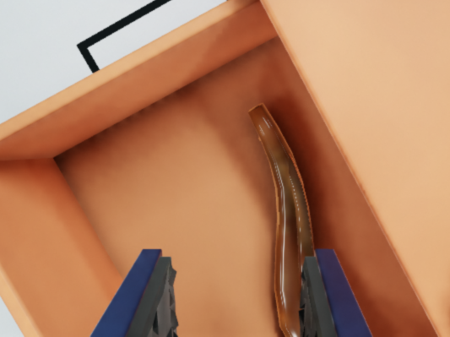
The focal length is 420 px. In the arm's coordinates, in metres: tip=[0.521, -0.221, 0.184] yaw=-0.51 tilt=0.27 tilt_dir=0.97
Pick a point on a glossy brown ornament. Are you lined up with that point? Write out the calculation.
Glossy brown ornament: at (287, 282)
Spot straight below the gripper: (241, 226)
Error right in the picture ≈ 0.018 m
Error up in the picture ≈ -0.020 m
Picture right, in the arm's axes = (cos(yaw), sin(yaw)) = (cos(-0.51), sin(-0.51)) = (0.873, -0.488)
Picture up, in the arm's axes = (-sin(yaw), cos(yaw)) = (0.488, 0.873)
Move = error right × picture right + error up × picture up = 0.018 × (0.873, -0.488) + (-0.020) × (0.488, 0.873) = (0.006, -0.026) m
New position = tip + move = (0.521, -0.221) + (0.006, -0.026) = (0.527, -0.247) m
Distance to move = √(0.006² + (-0.026)²) = 0.027 m
Lined up (within 0.02 m)? 0.027 ≥ 0.02, so no
